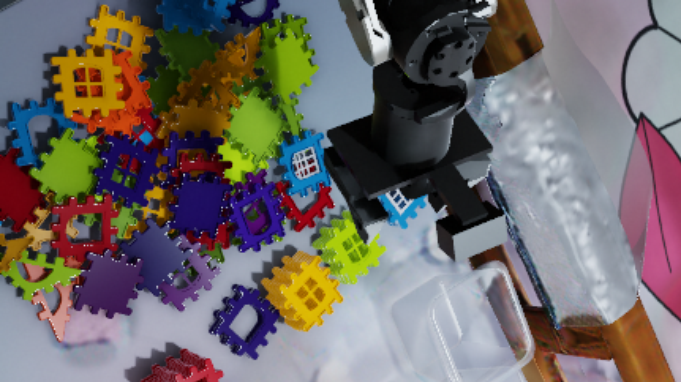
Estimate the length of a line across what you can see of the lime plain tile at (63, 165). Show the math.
Physical size: about 4.9 cm
Endpoints: (42, 151), (93, 186)
Apparent size = sqrt((93 - 42)^2 + (186 - 151)^2) = 62 px
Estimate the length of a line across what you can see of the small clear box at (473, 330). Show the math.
Physical size: about 11.7 cm
Endpoints: (407, 357), (522, 311)
Apparent size = sqrt((522 - 407)^2 + (357 - 311)^2) = 124 px
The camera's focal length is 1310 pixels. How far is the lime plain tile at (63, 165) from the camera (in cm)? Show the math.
Distance = focal length * physical size / apparent size = 1310 * 4.9 / 62 = 103.5 cm
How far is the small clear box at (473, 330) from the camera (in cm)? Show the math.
Distance = focal length * physical size / apparent size = 1310 * 11.7 / 124 = 123.6 cm
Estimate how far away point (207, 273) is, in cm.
109.6
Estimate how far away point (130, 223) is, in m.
1.06
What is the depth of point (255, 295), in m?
1.13
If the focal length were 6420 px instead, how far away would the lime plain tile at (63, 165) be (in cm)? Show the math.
Distance = focal length * physical size / apparent size = 6420 * 4.9 / 62 = 507.4 cm
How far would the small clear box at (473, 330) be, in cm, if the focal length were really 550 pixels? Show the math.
Distance = focal length * physical size / apparent size = 550 * 11.7 / 124 = 51.9 cm
